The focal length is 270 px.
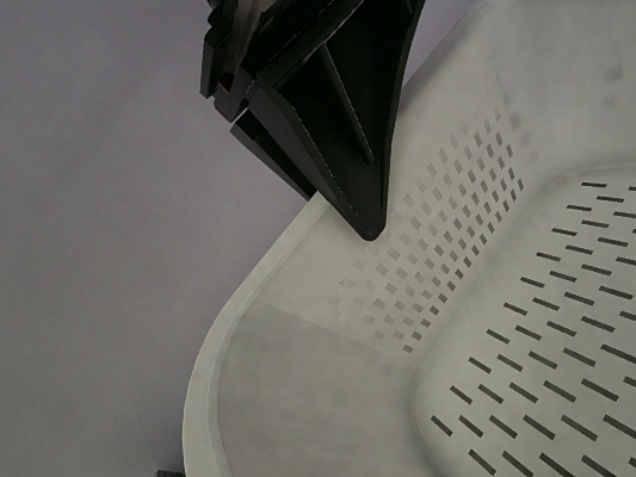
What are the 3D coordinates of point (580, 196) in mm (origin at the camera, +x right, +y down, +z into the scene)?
(154, -25, 165)

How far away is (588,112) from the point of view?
0.156m

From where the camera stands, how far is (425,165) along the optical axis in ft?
0.450

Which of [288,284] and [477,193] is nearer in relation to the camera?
[288,284]

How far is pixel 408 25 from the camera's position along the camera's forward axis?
10.1 centimetres

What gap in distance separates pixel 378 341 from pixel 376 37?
138 mm

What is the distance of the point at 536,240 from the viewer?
0.164m

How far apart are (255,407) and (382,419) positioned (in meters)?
0.070

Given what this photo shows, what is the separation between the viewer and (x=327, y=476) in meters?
0.089

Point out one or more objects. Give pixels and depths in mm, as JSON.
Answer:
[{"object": "white plastic basket", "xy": [307, 371], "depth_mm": 119}]

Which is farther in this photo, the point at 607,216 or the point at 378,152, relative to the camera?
the point at 607,216

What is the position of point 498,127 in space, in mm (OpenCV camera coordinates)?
(100, -62, 155)

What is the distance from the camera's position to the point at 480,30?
13.9cm

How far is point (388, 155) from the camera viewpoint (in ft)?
0.391

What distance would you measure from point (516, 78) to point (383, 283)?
13.5 centimetres

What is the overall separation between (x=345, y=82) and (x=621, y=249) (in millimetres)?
158

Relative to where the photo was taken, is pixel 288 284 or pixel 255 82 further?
pixel 288 284

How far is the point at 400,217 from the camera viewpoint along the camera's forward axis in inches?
10.73
